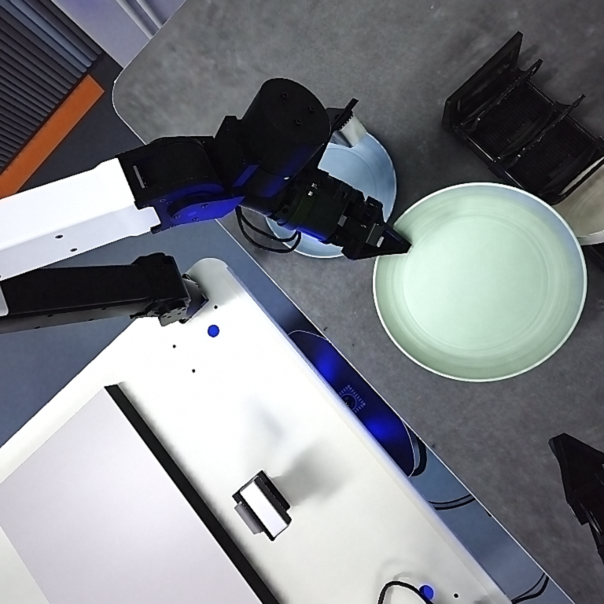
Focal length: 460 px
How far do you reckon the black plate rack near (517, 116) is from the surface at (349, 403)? 79.5 centimeters
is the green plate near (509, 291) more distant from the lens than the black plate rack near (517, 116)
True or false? False
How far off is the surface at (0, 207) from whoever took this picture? 32.9 centimeters
